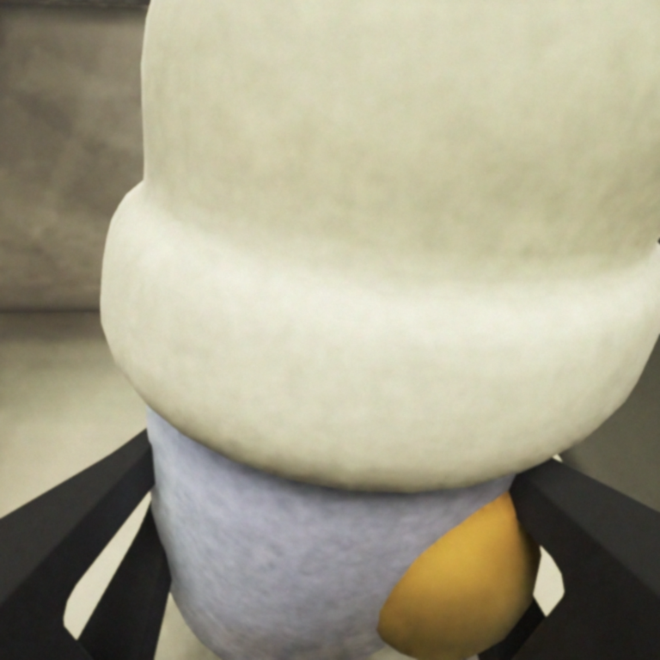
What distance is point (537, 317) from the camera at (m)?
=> 0.039 m or so.
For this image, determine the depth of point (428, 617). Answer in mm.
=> The depth is 67 mm.
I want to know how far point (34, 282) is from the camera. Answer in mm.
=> Close to 302 mm.
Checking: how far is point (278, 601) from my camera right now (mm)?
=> Approximately 70 mm.
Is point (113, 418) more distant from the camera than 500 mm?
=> No
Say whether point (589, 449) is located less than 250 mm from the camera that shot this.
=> Yes
